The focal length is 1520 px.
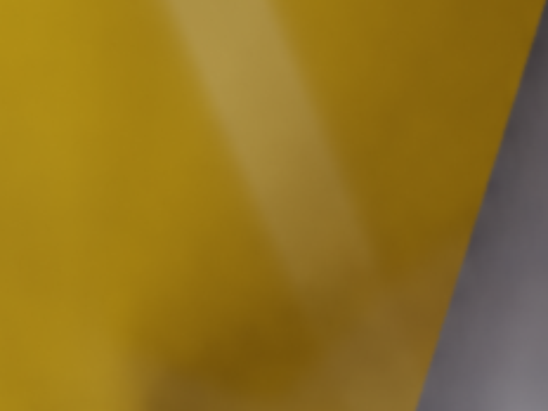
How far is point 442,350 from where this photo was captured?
0.129 m

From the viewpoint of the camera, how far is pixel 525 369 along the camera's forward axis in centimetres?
12.8

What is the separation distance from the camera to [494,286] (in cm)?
12.5

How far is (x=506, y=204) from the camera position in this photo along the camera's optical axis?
0.121m

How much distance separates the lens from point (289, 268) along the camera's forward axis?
94 millimetres

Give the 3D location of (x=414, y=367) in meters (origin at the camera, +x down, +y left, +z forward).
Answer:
(0.010, -0.009, 0.096)

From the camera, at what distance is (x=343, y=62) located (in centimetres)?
8.7

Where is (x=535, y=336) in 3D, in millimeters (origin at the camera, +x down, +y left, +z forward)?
(11, -22, 127)

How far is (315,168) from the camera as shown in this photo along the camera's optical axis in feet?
0.296

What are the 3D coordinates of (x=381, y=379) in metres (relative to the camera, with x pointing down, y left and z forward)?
(0.011, -0.007, 0.097)

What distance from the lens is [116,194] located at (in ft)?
0.306

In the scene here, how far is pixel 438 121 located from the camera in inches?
3.44

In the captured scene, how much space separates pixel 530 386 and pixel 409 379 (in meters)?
0.035

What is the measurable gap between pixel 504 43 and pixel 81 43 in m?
0.024
